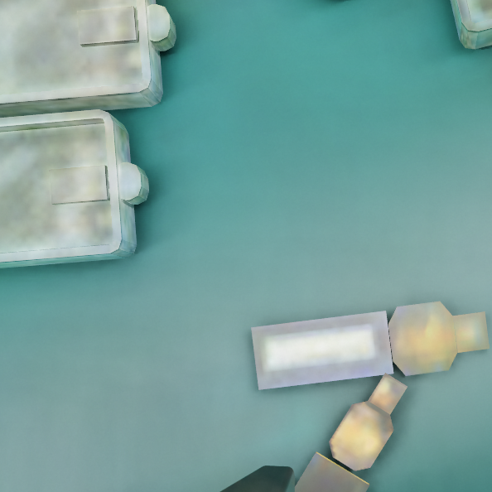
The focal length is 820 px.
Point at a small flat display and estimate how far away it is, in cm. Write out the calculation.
Location: (411, 339)
Endpoints: (255, 360), (486, 330)
Size in the image = √((486 − 255)² + (360 − 330)²) = 233 px
True size ≈ 4.4 cm
Depth = focal length × true size / size in the image = 820 × 4.4 / 233 = 15.5 cm
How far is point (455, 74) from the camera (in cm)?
15.6
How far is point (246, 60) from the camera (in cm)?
15.7
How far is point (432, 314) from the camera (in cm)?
15.4
